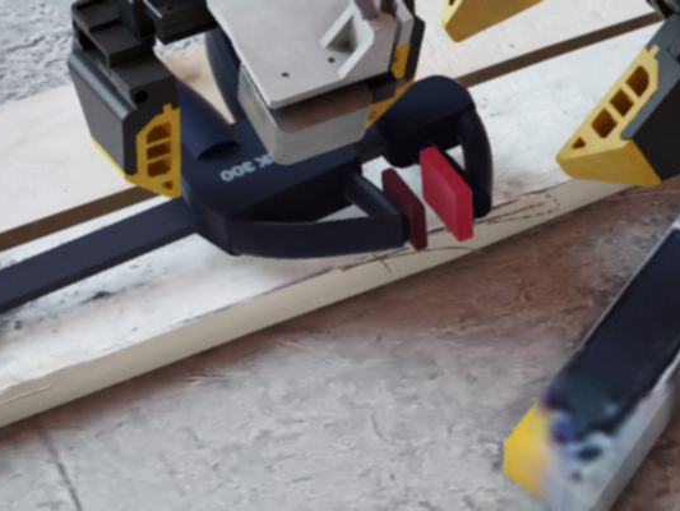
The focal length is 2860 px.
pixel x=0, y=141 depth value	1.29m
distance between pixel x=476, y=76 and pixel x=360, y=26	0.23m
pixel x=172, y=291 depth from viewpoint	1.22m
pixel x=306, y=134 distance to camera	1.10m
farther from viewpoint pixel x=476, y=76 vs pixel x=360, y=26	pixel x=476, y=76
